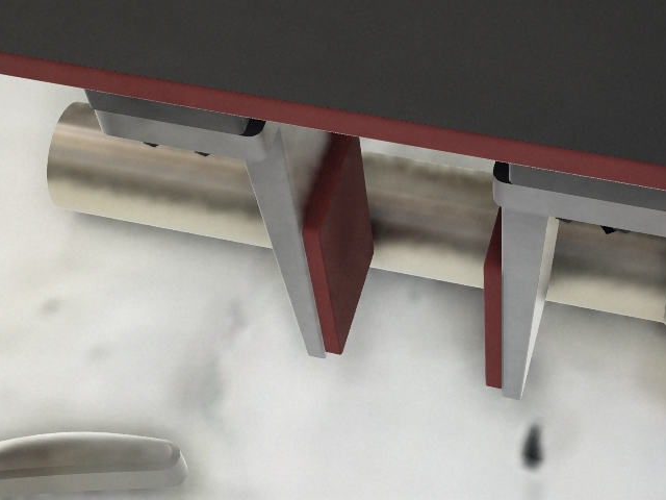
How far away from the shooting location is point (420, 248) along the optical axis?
0.953 feet

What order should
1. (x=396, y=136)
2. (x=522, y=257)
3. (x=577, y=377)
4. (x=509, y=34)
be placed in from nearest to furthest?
1. (x=509, y=34)
2. (x=396, y=136)
3. (x=522, y=257)
4. (x=577, y=377)

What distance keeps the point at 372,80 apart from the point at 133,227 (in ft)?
0.446

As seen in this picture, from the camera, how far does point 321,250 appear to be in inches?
9.90

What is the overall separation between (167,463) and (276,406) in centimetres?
2.8

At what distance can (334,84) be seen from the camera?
0.195 meters

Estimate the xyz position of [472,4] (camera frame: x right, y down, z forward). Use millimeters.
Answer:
(16, -28, 175)

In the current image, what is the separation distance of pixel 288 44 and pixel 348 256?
0.085 metres

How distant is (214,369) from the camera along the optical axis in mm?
300

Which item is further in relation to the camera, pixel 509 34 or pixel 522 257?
pixel 522 257

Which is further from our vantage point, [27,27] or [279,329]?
[279,329]

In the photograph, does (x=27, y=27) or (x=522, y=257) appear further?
(x=522, y=257)

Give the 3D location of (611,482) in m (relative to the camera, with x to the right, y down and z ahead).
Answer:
(0.050, 0.042, 0.280)

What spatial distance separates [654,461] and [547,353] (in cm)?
2.9

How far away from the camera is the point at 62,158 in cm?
30.6

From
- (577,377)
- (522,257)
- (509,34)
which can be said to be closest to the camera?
(509,34)

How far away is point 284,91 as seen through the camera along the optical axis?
0.654 feet

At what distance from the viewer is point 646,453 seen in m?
0.282

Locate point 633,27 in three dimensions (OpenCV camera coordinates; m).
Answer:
(0.033, -0.024, 0.171)

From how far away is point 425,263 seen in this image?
0.960ft

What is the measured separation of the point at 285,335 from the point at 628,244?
6.9 centimetres

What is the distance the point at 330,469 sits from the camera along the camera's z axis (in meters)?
0.286
